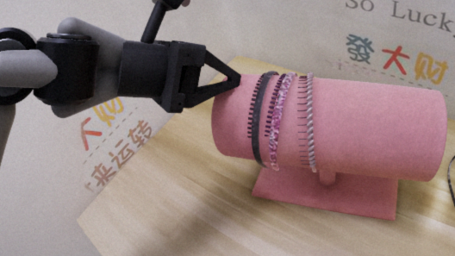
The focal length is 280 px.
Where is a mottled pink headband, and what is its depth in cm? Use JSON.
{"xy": [277, 114], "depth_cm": 30.3}
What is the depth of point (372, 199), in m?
0.42
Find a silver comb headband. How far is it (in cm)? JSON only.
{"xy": [313, 164], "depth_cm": 31.9}
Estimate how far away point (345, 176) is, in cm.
45.4
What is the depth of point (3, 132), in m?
0.17
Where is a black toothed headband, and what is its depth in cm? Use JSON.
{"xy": [257, 114], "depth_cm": 31.1}
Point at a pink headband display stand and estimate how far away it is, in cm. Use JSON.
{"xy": [359, 137], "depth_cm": 28.3}
